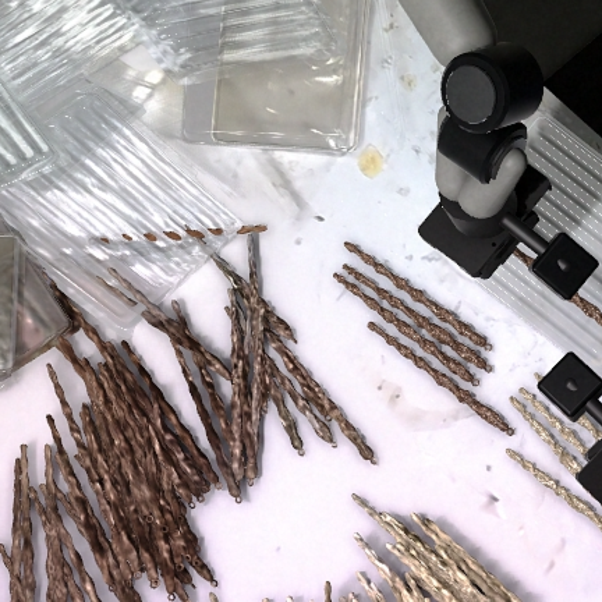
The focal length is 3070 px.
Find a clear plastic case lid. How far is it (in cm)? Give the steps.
Position in the image: (310, 113)
Opposite edges: (211, 70), (360, 74)
Size in pixels = √((360 - 211)² + (74 - 70)²) = 149 px
Actual size ≈ 13.0 cm
Distance from the camera = focal length · actual size / size in pixels = 3070 · 13.0 / 149 = 267.9 cm
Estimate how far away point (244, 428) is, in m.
2.63
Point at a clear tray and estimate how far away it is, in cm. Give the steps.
Position in the image: (162, 25)
Opposite edges: (141, 43), (330, 43)
Size in pixels = 330 - 141 = 189 px
Actual size ≈ 16.6 cm
Distance from the camera = focal length · actual size / size in pixels = 3070 · 16.6 / 189 = 269.6 cm
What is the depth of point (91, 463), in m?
2.60
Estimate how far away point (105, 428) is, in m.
2.61
